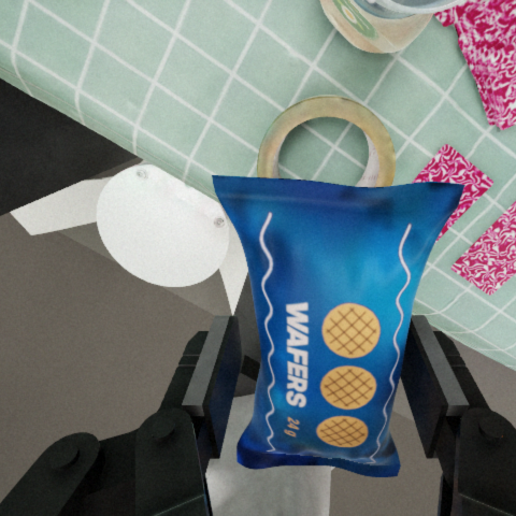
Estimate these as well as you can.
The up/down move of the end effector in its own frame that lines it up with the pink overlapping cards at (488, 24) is 10.6 cm up.
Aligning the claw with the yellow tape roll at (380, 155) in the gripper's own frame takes 4.7 cm to the right and 2.7 cm up.
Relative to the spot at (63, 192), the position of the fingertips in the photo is lower.
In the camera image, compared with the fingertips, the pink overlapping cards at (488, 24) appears higher.
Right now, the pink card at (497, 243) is 26.8 cm from the gripper tips.
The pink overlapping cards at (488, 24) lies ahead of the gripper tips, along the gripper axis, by 20.2 cm.
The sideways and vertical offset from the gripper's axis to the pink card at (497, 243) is 17.3 cm to the right and 6.2 cm down.
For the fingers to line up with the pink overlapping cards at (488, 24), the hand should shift 12.4 cm to the right.
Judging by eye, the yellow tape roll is 23.8 cm from the camera.
